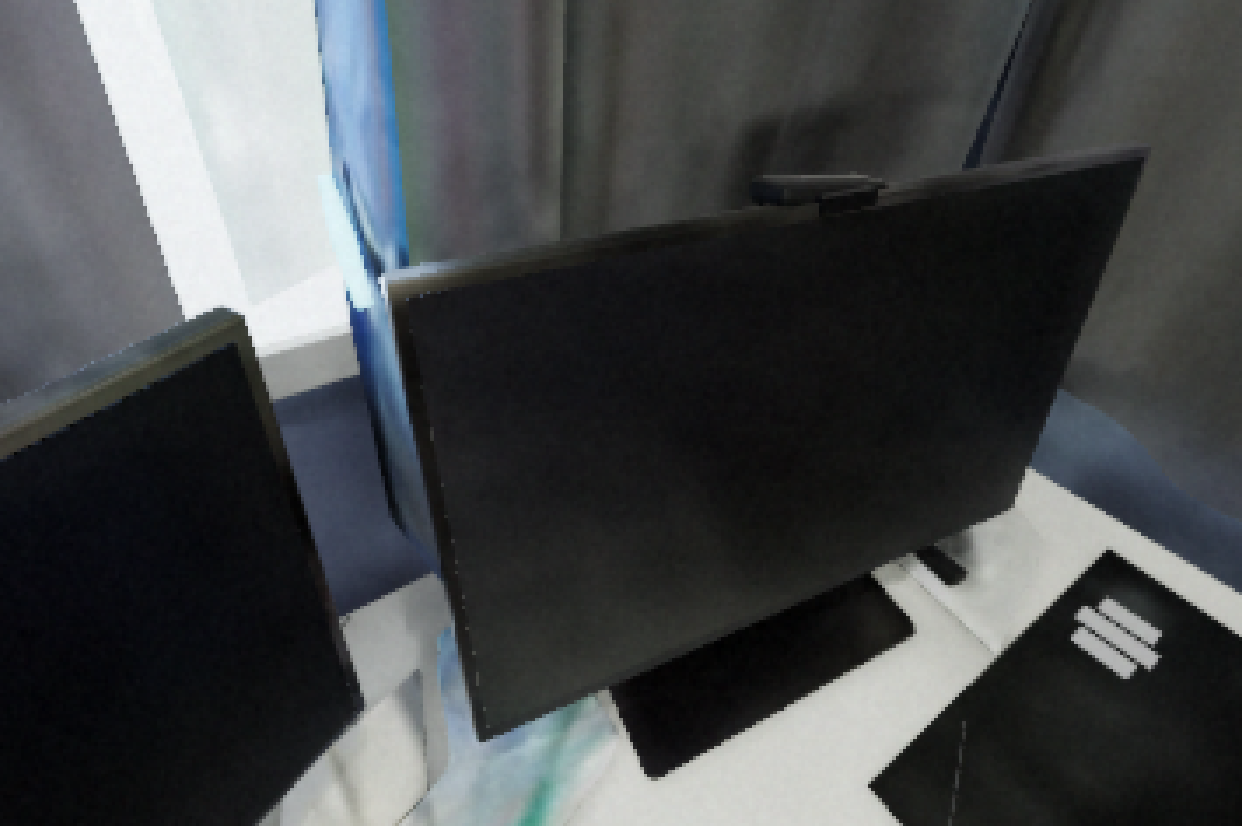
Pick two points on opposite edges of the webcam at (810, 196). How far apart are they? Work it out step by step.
Actual size: about 7.4 cm
Edges: (749, 196), (877, 196)
Apparent size = 877 - 749 = 128 px
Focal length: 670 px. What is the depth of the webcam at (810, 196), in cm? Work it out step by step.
Distance = focal length * actual size / apparent size = 670 * 7.4 / 128 = 38.7 cm
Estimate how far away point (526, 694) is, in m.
0.474
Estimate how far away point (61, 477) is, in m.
0.231
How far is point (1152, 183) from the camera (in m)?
0.664
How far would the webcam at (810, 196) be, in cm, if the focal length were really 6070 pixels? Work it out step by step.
Distance = focal length * actual size / apparent size = 6070 * 7.4 / 128 = 350.9 cm
